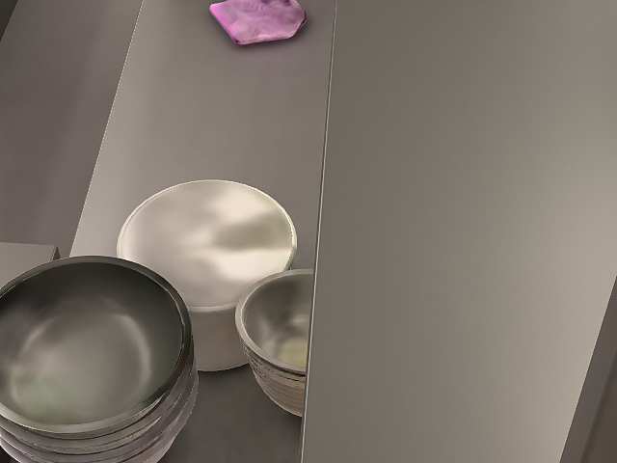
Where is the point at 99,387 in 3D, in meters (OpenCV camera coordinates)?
(-0.210, 0.157, 1.127)

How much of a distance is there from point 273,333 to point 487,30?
17.62 inches

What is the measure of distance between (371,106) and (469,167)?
3.57 inches

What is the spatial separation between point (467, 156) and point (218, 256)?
1.629 ft

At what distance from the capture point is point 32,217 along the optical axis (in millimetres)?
2579

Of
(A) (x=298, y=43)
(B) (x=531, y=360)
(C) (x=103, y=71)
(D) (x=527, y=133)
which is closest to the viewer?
(B) (x=531, y=360)

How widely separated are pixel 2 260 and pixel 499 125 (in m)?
0.783

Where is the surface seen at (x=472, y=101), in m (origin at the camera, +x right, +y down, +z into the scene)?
(0.119, -0.094, 0.812)

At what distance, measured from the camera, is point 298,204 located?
1.448m

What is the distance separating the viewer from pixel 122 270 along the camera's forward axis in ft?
3.818

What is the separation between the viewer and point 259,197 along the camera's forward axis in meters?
1.279

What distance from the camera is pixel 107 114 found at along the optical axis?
9.274ft

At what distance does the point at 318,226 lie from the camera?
727 millimetres

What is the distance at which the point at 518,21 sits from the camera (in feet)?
2.882

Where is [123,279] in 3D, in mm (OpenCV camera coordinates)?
(-193, 50, 1171)

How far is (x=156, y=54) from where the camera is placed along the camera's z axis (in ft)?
5.478

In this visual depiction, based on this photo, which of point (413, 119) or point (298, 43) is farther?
point (298, 43)

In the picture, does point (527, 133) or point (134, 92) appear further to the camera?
point (134, 92)

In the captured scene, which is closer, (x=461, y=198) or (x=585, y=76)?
(x=461, y=198)

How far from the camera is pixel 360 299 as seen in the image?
0.683 meters

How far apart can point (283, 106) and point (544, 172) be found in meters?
0.855

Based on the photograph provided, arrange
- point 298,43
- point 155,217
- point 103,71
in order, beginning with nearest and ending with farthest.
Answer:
point 155,217
point 298,43
point 103,71

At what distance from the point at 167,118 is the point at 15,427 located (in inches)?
24.63
